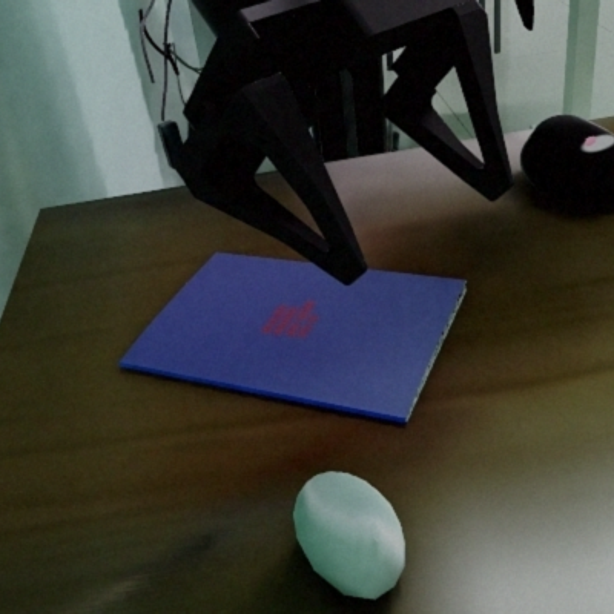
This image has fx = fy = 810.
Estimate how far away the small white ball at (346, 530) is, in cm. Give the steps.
True size: about 6.2 cm
Opposite edges: (302, 486), (397, 581)
Apparent size = sqrt((397 - 302)^2 + (581 - 486)^2) = 134 px
Distance from the camera = focal length * true size / apparent size = 810 * 6.2 / 134 = 37.5 cm
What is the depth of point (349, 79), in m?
1.034
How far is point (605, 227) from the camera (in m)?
0.640
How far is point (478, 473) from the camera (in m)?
0.447
